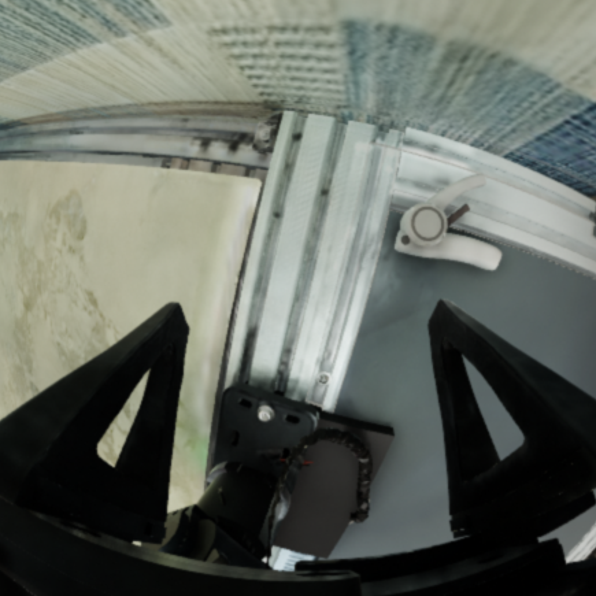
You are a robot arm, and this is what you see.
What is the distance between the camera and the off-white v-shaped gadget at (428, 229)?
approximately 163 millimetres
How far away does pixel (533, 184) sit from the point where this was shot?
approximately 173 millimetres
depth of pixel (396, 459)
approximately 220 millimetres
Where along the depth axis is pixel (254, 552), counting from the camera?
approximately 161 millimetres
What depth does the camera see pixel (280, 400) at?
approximately 206 millimetres
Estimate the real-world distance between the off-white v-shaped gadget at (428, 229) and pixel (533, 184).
approximately 114 millimetres
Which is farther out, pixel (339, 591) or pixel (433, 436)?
pixel (433, 436)
